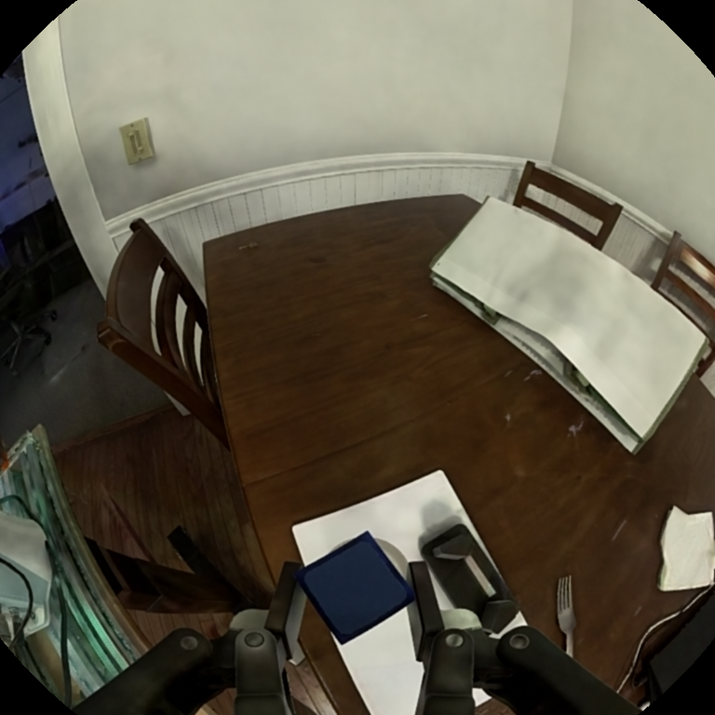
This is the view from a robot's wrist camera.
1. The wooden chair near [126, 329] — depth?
approximately 323 millimeters
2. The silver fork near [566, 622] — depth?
approximately 216 millimeters
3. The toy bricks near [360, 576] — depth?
approximately 86 millimeters
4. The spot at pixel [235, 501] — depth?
approximately 1047 millimeters
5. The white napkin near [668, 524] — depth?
approximately 259 millimeters
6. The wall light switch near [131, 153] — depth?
approximately 524 millimeters
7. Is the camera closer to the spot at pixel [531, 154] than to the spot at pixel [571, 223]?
nope
